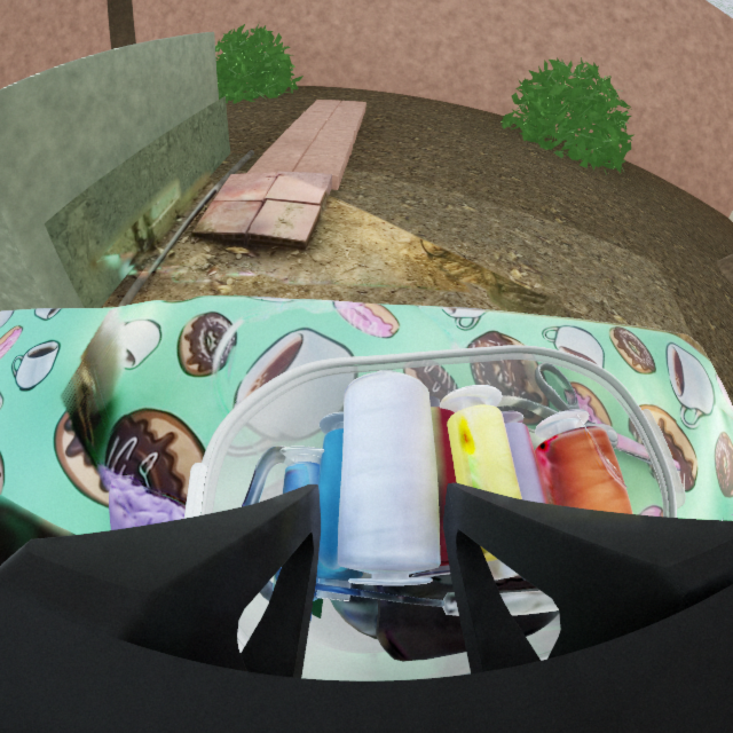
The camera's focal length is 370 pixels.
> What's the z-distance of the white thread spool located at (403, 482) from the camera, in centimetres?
9
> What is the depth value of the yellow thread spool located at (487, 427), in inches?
4
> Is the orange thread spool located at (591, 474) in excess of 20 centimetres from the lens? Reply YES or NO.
NO
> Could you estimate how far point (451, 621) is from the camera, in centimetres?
10
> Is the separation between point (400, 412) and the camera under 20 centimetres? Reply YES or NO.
YES
